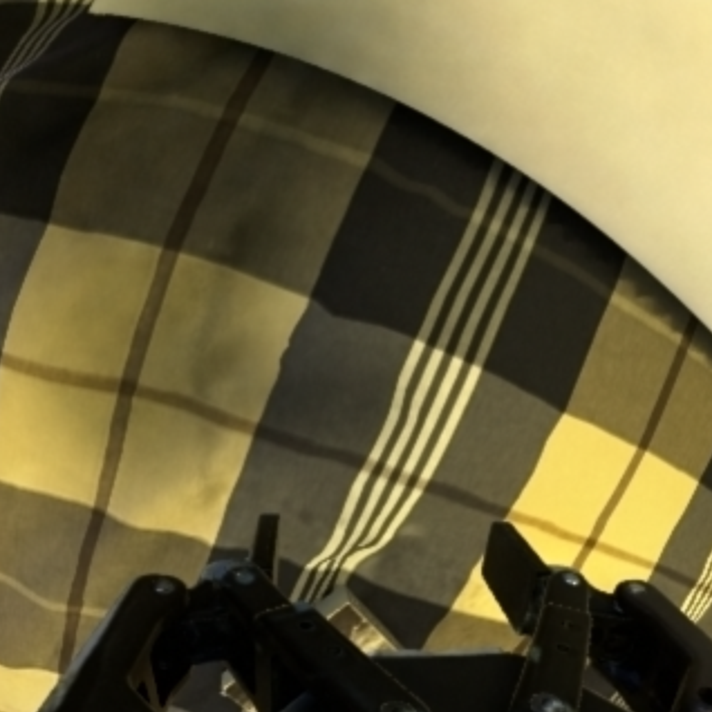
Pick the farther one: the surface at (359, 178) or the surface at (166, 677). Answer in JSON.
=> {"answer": "surface at (359, 178)"}
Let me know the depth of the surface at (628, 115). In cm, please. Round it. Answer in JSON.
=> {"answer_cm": 18}
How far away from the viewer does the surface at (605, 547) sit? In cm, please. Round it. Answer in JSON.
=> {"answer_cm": 30}
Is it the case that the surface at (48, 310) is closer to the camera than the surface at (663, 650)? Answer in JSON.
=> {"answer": false}
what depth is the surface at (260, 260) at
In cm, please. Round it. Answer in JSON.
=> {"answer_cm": 24}
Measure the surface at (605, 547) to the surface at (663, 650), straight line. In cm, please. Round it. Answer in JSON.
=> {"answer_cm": 25}
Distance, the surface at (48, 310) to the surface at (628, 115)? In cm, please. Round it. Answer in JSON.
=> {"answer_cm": 29}
